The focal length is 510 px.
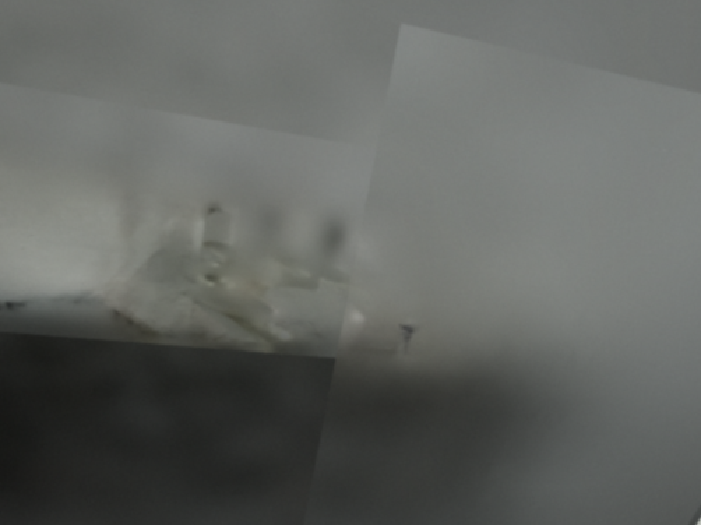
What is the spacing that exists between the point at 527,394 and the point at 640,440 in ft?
1.488

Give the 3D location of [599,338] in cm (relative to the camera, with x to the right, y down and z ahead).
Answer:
(67.1, 20.5, 133.0)

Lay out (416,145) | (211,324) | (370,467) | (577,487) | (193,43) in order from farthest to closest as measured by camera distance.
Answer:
1. (577,487)
2. (370,467)
3. (211,324)
4. (416,145)
5. (193,43)

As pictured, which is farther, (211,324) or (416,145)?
(211,324)

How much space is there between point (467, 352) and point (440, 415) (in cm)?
20.6

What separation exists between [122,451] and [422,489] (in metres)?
0.823

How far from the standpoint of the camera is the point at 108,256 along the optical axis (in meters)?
1.101

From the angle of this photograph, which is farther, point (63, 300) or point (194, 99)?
point (63, 300)

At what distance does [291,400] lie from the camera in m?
1.298

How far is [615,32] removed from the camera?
3.362ft

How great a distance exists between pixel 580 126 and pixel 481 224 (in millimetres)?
297

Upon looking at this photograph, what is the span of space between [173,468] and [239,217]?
2.336ft

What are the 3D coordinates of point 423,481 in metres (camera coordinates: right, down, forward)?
(0.216, 0.638, 1.464)

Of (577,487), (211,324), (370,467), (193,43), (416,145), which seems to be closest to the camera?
(193,43)

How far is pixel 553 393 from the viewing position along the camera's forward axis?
138.7 cm

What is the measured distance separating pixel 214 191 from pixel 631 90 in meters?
0.912

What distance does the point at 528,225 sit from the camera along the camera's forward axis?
1.175 metres

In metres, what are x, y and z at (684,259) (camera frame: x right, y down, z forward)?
(0.857, -0.008, 1.259)

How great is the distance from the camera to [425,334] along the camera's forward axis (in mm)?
1264

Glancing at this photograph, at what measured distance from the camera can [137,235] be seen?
1.090 metres

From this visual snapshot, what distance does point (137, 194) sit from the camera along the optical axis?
1.057m

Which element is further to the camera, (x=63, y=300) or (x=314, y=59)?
(x=63, y=300)

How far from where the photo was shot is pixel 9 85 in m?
0.959
